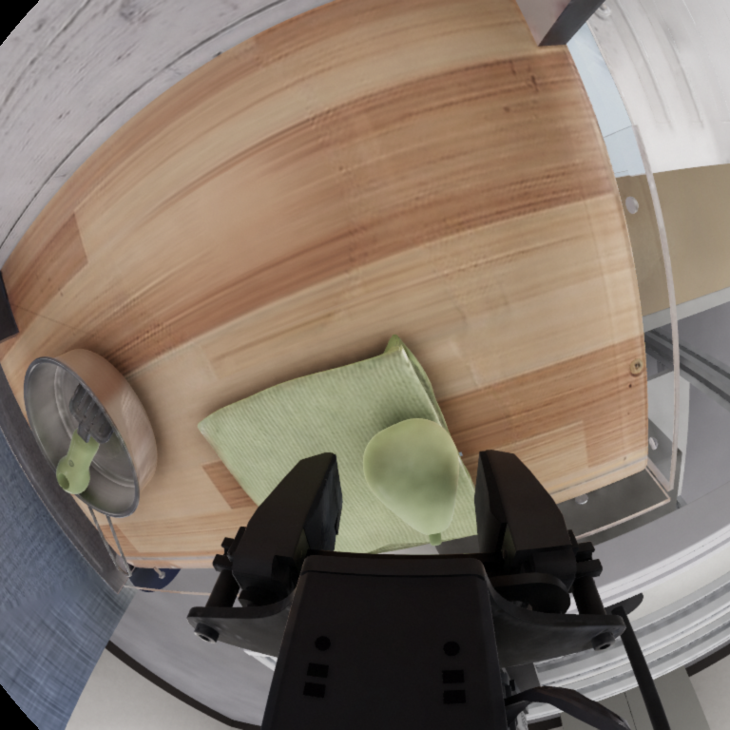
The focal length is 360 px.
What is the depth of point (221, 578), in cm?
7.0
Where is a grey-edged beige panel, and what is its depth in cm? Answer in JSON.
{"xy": [725, 296], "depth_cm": 20.6}
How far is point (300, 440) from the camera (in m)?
0.147
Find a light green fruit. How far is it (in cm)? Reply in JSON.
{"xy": [418, 489], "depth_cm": 11.3}
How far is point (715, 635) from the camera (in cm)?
32.5
